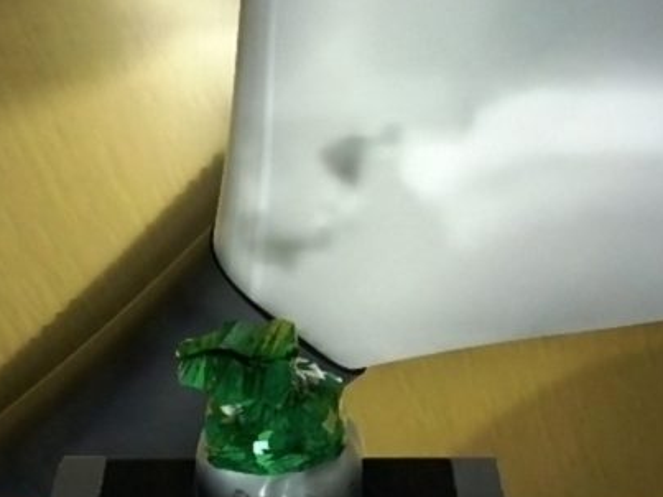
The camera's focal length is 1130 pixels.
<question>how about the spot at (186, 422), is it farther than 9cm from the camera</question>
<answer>yes</answer>
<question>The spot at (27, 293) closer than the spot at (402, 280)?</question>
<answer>no</answer>
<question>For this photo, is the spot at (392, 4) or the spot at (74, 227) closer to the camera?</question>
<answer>the spot at (392, 4)</answer>
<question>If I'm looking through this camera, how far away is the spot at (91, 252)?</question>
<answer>20.5cm</answer>
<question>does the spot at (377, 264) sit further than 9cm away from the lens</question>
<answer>yes</answer>
